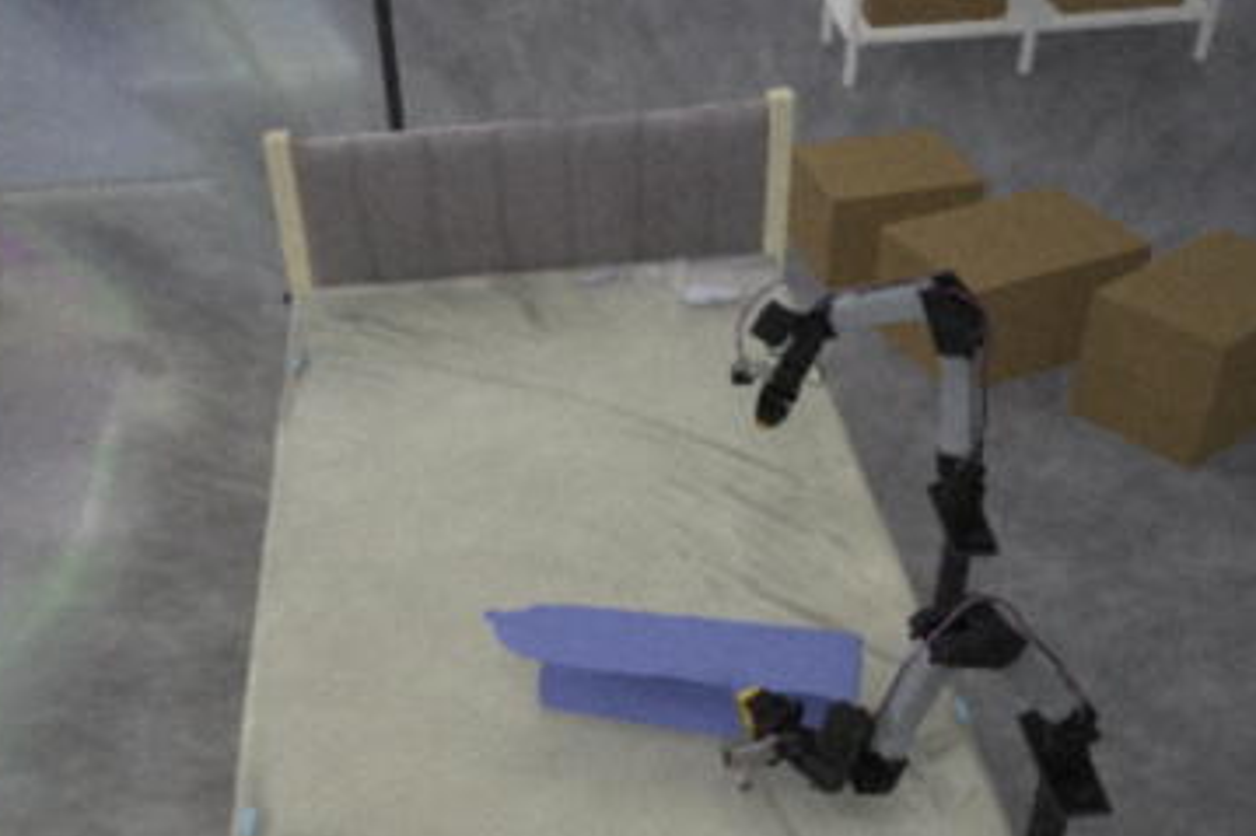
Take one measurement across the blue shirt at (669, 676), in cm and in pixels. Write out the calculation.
Actual size ≈ 18.3 cm
Opposite edges: (664, 726), (676, 616)
Size in pixels = √((676 - 664)² + (726 - 616)²) = 111 px
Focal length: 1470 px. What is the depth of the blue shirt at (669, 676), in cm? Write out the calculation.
Depth = focal length × actual size / size in pixels = 1470 × 18.3 / 111 = 242.4 cm
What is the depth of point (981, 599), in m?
1.979
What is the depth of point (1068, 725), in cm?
212.3
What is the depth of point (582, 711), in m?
2.380
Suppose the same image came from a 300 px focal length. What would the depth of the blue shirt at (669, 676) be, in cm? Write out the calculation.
Depth = focal length × actual size / size in pixels = 300 × 18.3 / 111 = 49.5 cm
